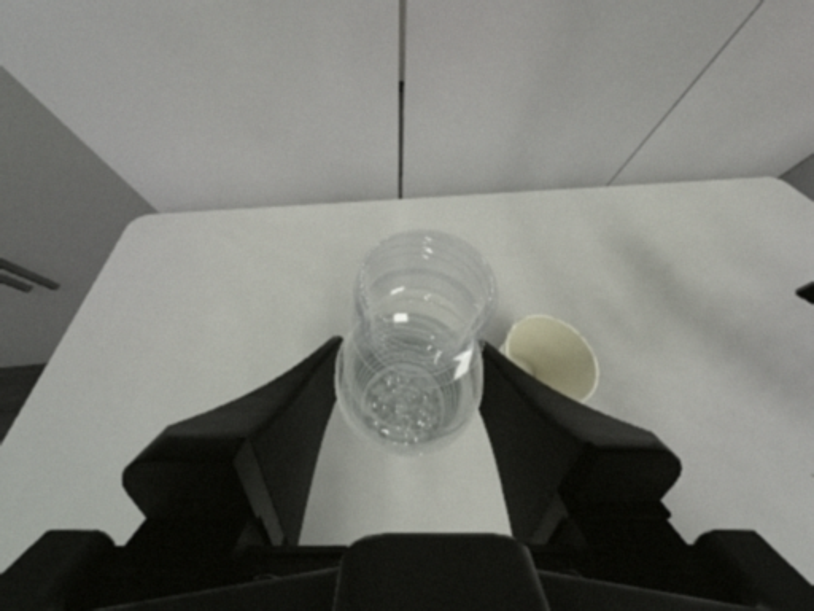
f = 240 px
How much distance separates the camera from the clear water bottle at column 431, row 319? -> 4.6 in
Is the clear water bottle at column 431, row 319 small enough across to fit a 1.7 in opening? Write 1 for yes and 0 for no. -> 1
